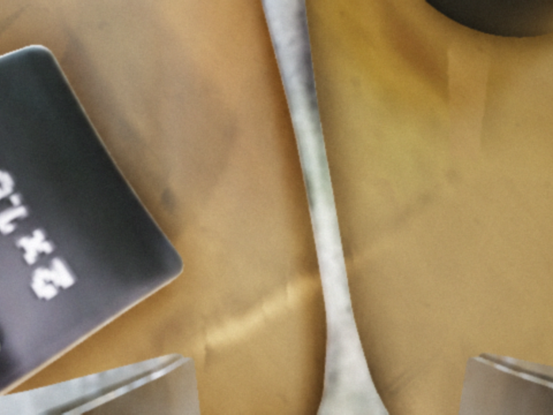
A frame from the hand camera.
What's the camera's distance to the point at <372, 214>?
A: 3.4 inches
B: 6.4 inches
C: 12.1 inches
B
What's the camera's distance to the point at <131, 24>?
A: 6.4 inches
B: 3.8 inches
A
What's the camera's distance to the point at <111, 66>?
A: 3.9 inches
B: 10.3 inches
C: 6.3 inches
C
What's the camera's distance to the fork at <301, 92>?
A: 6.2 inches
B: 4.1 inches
A
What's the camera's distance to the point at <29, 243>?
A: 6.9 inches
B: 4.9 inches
B
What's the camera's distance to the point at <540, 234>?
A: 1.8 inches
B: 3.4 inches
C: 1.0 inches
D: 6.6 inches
D
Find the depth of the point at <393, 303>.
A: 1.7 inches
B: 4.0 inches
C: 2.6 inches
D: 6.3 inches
D
